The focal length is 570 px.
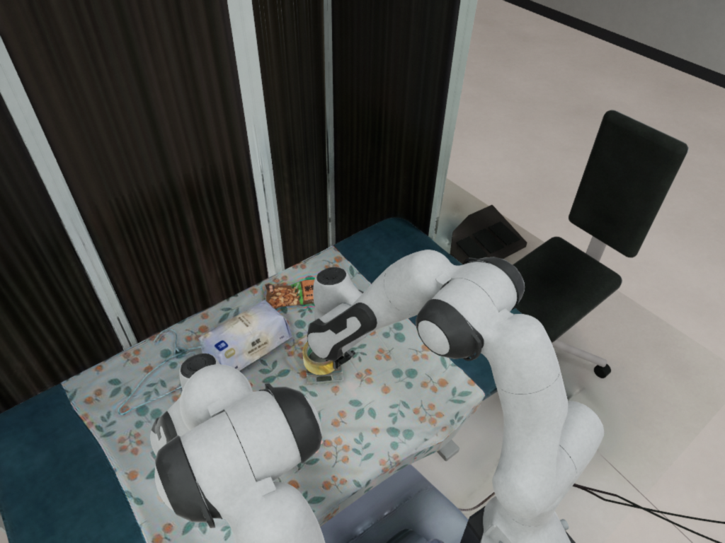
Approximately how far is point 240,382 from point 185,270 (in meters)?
1.114

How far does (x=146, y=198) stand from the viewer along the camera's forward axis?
1.599 metres

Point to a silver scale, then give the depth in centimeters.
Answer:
[339, 375], 156.4 centimeters

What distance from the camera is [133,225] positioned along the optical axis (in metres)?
1.629

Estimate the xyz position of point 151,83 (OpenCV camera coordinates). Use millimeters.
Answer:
(-519, -463, 1408)

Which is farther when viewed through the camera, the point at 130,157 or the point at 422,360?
the point at 422,360

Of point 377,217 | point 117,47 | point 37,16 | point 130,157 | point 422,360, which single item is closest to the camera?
point 37,16

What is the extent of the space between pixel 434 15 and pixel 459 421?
3.514 feet

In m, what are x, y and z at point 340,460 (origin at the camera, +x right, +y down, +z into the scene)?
(-0.055, 0.465, 1.409)

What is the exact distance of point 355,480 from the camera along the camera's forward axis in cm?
137.4

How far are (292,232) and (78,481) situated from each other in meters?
1.048

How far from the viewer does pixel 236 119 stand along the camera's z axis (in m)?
1.605

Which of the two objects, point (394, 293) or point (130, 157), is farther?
point (130, 157)

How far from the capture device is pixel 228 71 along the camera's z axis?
59.17 inches

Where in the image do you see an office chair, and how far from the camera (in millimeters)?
(623, 206), 2070 millimeters

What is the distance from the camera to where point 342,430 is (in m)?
1.464

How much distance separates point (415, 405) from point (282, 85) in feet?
3.257

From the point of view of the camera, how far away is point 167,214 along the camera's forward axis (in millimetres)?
1671

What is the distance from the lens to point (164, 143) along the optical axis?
1528 mm
